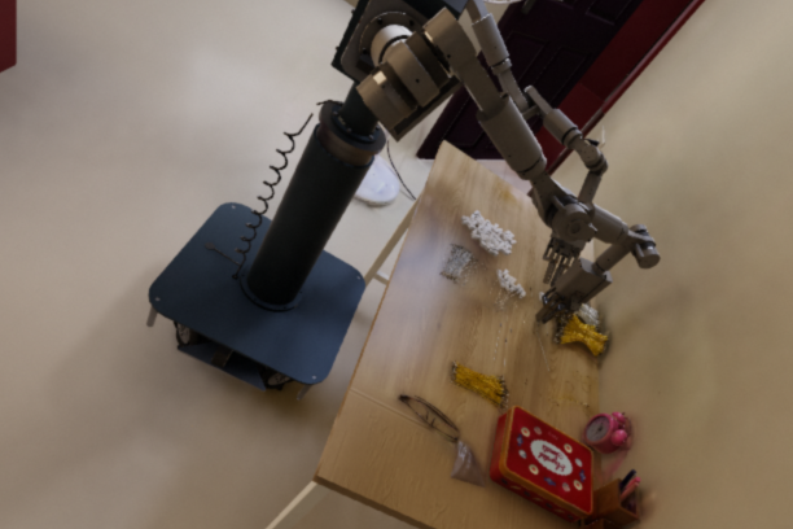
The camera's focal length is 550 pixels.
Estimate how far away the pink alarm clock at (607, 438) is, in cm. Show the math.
Physical span ≈ 8.9 cm
Edges: (607, 413), (607, 453)
Span in pixels = 453 - 413 = 40 px
Depth = focal length · physical span / span in pixels = 550 · 8.9 / 40 = 122.4 cm
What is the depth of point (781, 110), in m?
1.319
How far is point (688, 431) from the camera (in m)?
1.075
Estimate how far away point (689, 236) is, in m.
1.396
